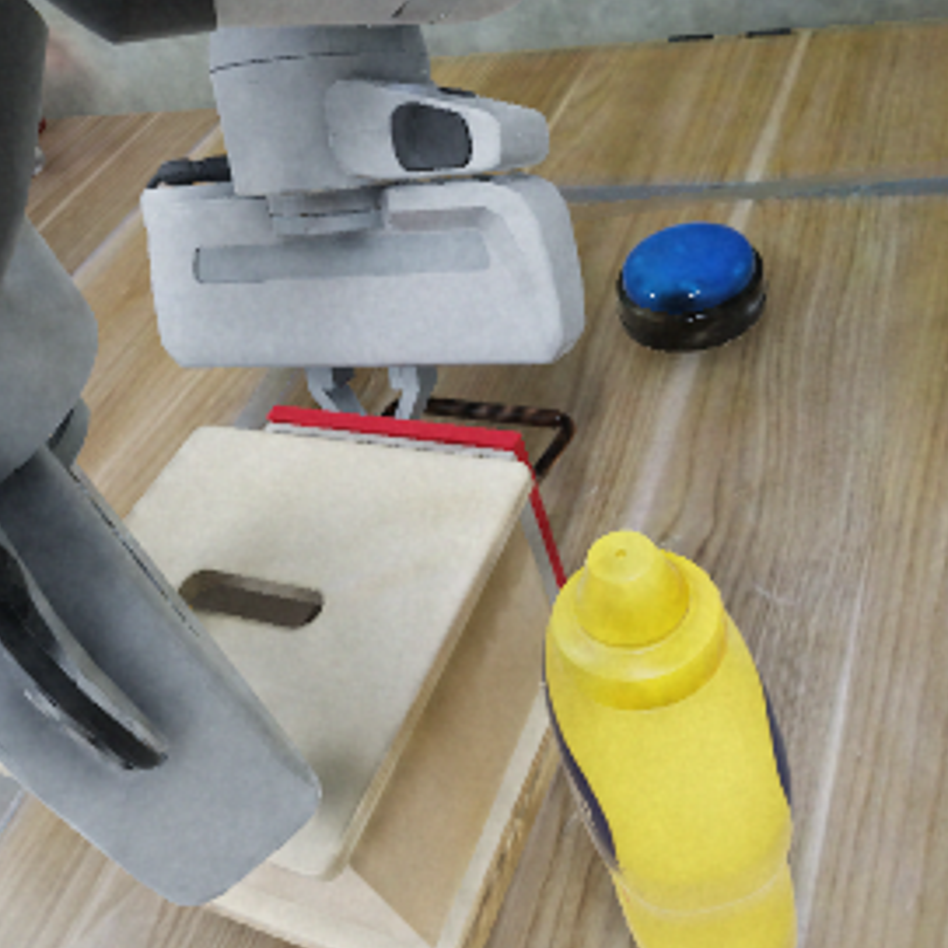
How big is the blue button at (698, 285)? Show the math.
Real span ≈ 8.4 cm
Edges: (615, 306), (764, 269)
Span in the image = √((764 - 615)² + (306 - 269)²) = 154 px
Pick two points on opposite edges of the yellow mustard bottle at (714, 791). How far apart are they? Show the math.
Real span ≈ 5.1 cm
Edges: (591, 832), (790, 766)
Span in the image = √((790 - 591)² + (832 - 766)²) = 210 px
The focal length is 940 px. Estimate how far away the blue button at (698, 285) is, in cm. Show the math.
Distance from the camera = focal length × real span / span in the image = 940 × 8.4 / 154 = 51.3 cm
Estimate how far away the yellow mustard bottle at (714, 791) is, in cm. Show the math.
Distance from the camera = focal length × real span / span in the image = 940 × 5.1 / 210 = 22.8 cm
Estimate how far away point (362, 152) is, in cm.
35.7
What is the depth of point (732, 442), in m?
0.483
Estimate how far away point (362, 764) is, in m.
0.261
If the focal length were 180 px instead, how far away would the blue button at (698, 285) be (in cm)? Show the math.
Distance from the camera = focal length × real span / span in the image = 180 × 8.4 / 154 = 9.8 cm
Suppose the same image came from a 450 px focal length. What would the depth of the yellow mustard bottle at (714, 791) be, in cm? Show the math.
Distance from the camera = focal length × real span / span in the image = 450 × 5.1 / 210 = 10.9 cm
